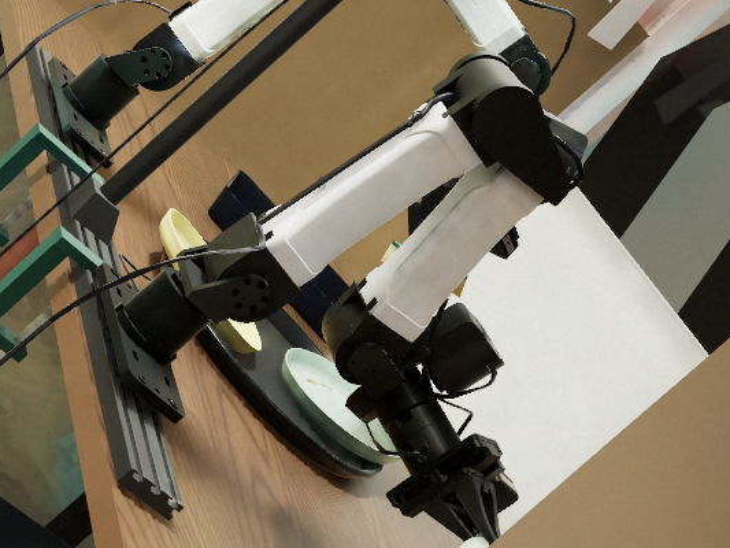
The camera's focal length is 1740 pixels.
Which has the larger depth value, the spot at pixel column 401, row 267 or the spot at pixel column 555, row 469?

spot at pixel column 555, row 469

Of the spot at pixel column 373, row 337 and the spot at pixel column 354, row 144, is the latter farther from the camera? Return a boolean.

true

What's the camera-distance offset of the spot at pixel column 666, row 154 beyond the spot at pixel column 70, row 171 in m? Digits only.

0.75

From where this photo was taken, how far away is the spot at pixel column 211, row 139 in m? Digits only.

2.64

how far between the spot at pixel column 666, row 154 and the spot at pixel column 70, row 171
Report lengths in m. Digits only.

1.07

